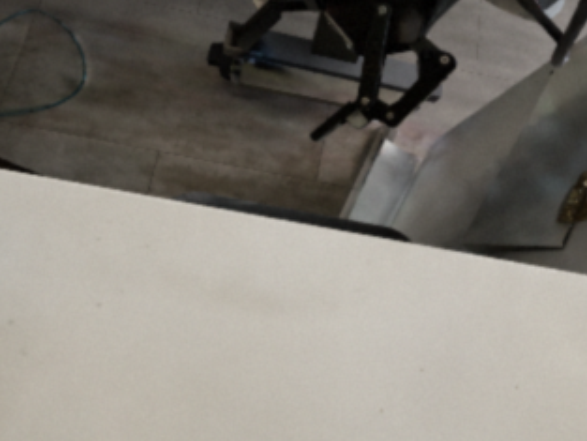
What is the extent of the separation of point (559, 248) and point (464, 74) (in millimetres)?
1042

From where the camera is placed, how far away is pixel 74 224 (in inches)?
8.79

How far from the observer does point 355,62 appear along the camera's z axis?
99.7 centimetres

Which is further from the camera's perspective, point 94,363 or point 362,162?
point 362,162

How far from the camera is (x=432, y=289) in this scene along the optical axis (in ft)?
0.778

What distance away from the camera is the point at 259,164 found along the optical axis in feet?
3.659

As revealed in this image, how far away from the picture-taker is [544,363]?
0.782 feet

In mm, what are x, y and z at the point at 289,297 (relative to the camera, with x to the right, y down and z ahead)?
(-2, 42, 230)

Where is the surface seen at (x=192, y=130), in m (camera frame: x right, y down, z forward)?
(-0.297, -0.272, 1.108)

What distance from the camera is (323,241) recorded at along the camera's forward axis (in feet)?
0.769

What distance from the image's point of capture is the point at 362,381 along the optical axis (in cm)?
22.8

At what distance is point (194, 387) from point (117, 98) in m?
1.091

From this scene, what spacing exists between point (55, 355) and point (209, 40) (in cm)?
113.1

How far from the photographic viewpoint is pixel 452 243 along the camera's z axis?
56.8 cm

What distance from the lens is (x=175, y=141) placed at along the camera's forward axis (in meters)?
1.101

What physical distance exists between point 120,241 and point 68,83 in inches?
43.80

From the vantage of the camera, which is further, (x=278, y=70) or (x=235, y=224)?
(x=278, y=70)

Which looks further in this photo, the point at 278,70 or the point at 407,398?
the point at 278,70

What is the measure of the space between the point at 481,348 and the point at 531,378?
34 mm

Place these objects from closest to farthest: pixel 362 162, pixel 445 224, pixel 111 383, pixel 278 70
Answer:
pixel 111 383, pixel 445 224, pixel 278 70, pixel 362 162

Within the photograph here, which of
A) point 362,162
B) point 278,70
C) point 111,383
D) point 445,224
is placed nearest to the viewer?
point 111,383

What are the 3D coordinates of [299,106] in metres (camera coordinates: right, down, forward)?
(0.017, -0.358, 1.144)

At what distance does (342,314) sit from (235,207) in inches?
13.59
